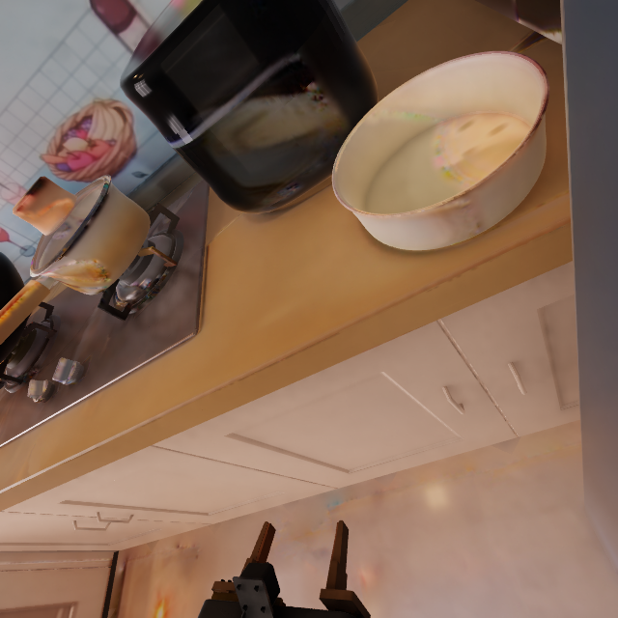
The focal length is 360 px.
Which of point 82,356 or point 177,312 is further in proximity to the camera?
point 82,356

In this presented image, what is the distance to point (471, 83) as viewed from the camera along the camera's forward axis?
35.9cm

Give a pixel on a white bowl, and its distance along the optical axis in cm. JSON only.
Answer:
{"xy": [407, 153], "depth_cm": 41.7}

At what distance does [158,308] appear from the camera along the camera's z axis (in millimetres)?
580

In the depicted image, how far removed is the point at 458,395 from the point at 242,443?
0.392 metres

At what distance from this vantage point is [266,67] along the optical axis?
1.159ft

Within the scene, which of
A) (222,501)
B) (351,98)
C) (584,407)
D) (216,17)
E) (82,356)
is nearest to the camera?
(584,407)

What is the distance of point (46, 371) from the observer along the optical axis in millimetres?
726

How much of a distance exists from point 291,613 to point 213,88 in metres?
0.468

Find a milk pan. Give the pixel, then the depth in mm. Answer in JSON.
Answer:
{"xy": [89, 263], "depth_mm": 540}

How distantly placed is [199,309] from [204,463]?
36.8 centimetres

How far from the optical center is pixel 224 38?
33.4 centimetres

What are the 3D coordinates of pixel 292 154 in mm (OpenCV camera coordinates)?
(-20, -182, 420)

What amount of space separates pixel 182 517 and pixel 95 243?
0.918 m

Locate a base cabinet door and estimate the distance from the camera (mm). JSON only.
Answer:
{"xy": [57, 528], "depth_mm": 1019}

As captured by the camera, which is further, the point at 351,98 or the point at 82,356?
the point at 82,356

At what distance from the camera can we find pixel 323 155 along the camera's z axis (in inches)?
16.77

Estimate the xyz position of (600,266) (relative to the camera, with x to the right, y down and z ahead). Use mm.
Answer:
(56, -8, 68)

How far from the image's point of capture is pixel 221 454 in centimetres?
68.5

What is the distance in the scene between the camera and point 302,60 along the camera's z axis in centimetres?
35.5

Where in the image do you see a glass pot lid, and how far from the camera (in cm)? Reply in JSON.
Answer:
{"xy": [58, 217], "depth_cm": 53.7}
